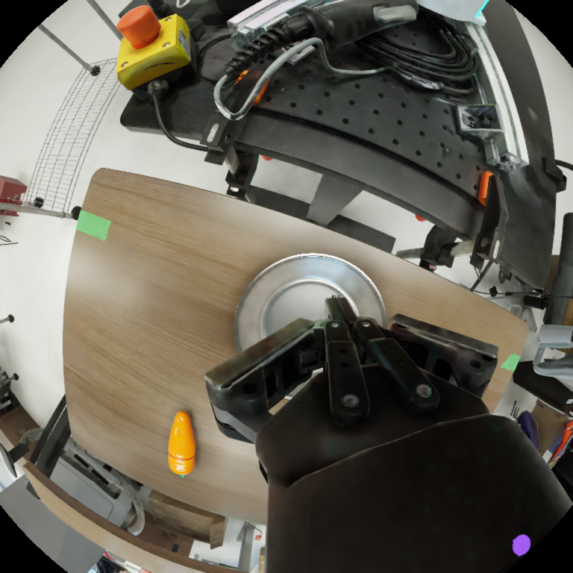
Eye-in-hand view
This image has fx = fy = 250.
Vertical misalignment, gripper frame, to the stop button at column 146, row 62: how much and which way?
Up by 22.9cm
Does the stop button appear on the right-hand side relative to the gripper? (Y/N)
N
After a 8.2cm push forward along its pointing axis, is the end effector still shy of the stop button? (Y/N)
N
